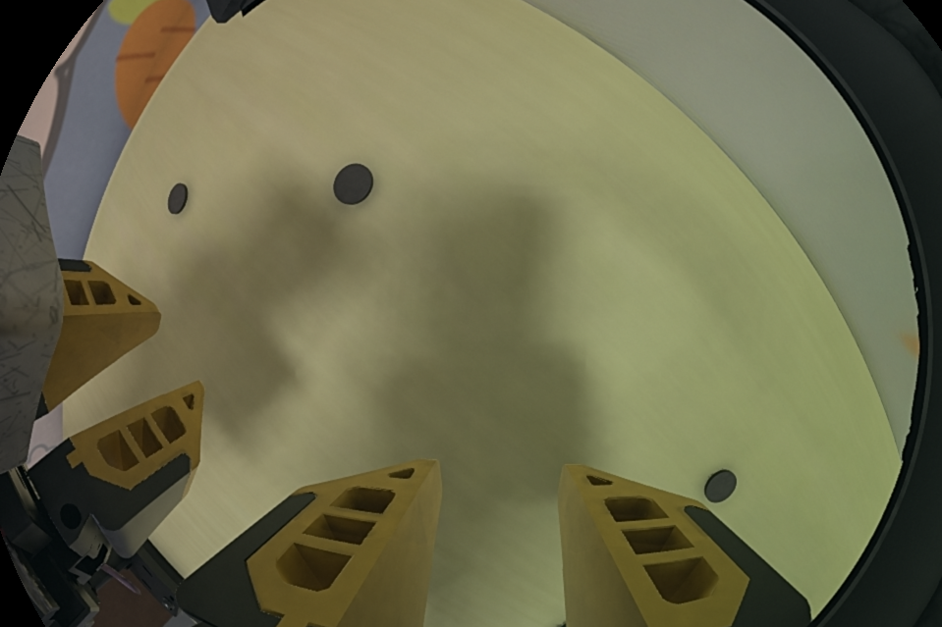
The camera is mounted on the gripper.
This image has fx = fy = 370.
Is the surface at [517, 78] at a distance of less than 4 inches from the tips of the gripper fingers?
no

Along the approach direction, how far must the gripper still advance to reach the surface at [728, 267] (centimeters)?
approximately 7.7 centimeters

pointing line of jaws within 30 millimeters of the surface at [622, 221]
no

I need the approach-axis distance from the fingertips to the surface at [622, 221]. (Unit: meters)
approximately 0.083 meters

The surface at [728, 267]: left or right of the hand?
right

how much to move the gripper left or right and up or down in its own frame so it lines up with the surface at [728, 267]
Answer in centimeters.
right by 10.1 centimeters and up by 4.3 centimeters

